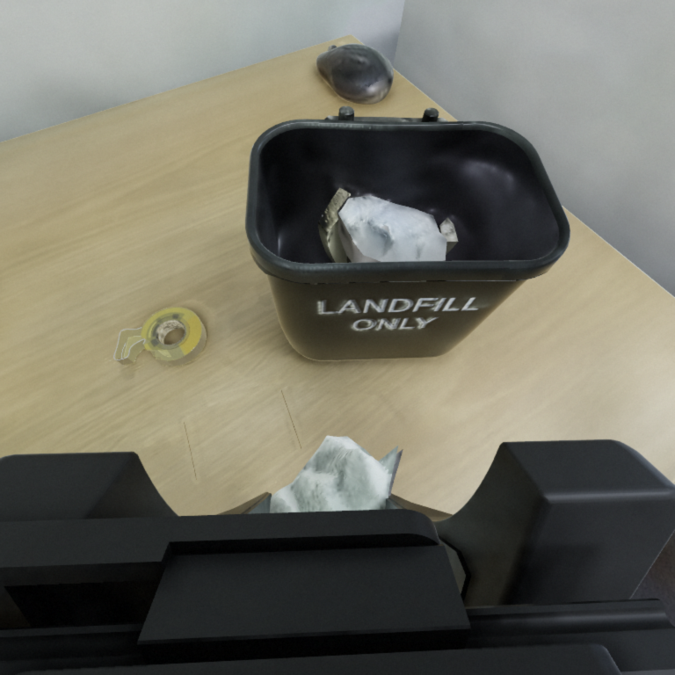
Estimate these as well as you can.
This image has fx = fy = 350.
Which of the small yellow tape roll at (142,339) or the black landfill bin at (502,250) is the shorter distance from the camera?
The black landfill bin.
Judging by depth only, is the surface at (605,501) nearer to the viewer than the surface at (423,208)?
Yes.
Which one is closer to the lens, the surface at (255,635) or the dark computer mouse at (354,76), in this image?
The surface at (255,635).
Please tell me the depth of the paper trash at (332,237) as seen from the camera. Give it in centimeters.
About 28cm.
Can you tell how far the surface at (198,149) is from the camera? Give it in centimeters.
About 46cm.
